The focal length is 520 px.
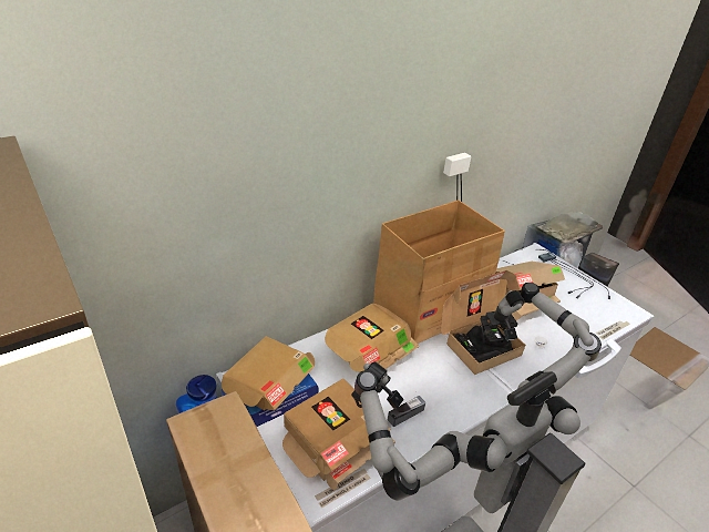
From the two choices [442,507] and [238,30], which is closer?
[238,30]

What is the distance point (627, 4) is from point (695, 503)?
101.42 inches

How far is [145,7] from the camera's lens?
1.392m

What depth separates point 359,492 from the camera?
1.754m

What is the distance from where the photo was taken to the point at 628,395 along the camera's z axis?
10.937 ft

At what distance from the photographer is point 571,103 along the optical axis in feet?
8.916

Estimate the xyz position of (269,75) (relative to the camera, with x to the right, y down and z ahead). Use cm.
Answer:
(-27.4, -61.5, 169.2)

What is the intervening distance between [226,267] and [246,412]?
0.558m

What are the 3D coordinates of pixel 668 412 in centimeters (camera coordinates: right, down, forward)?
(194.4, 90.9, 323.5)

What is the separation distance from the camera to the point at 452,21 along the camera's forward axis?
6.560 ft

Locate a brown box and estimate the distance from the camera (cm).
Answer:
[456, 319], 229.6 cm

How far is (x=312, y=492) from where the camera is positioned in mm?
1745

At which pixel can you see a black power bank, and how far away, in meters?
(393, 415), 1.956 meters

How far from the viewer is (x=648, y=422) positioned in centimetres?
316.4

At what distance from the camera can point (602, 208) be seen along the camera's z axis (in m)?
3.558

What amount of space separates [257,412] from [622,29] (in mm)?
2537

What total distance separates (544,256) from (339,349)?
145.0 centimetres

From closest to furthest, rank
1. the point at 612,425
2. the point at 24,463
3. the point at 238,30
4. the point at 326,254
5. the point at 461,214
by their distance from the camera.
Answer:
the point at 24,463 < the point at 238,30 < the point at 326,254 < the point at 461,214 < the point at 612,425

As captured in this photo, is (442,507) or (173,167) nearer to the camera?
(173,167)
